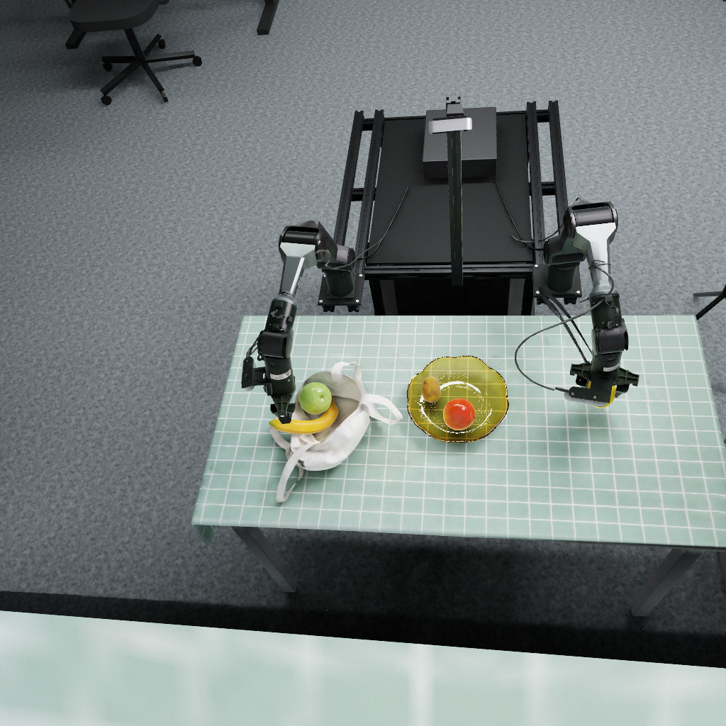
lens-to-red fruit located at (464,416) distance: 1.55 m
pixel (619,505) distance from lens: 1.46 m
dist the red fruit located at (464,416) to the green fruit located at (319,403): 0.35 m
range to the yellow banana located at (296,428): 1.60 m
